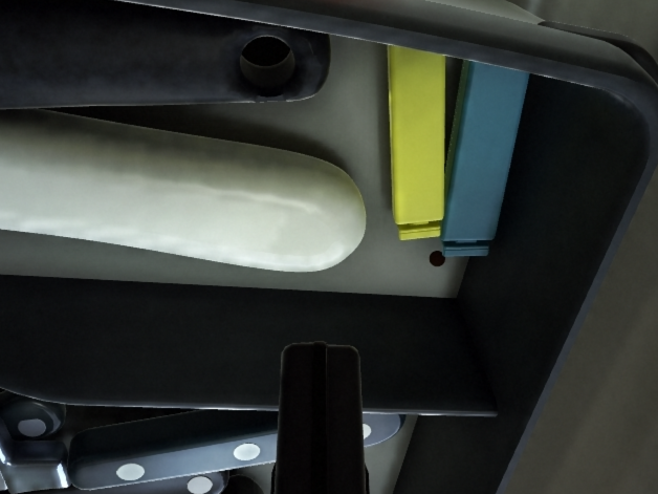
Input: Would you say point column 565, row 44 or the white rounded utensil handle at column 28, row 187 is farther from the camera?
Output: The white rounded utensil handle at column 28, row 187
Input: How far is the yellow bag clip at column 425, row 102 from me, looking through this camera (cm)?
Output: Roughly 20.8 cm
Input: Of the two, point column 638, row 236 and point column 133, row 193, which one is farther back?
Output: Point column 638, row 236
Input: Looking at this photo, what's the depth of point column 399, row 385 (cm)?
Output: Roughly 23.8 cm
Input: how far away is point column 79, row 122 from the camera in this shot
Measure in cm.
Output: Roughly 19.9 cm
Input: Point column 601, row 400 — depth (cm)?
Output: Roughly 25.2 cm
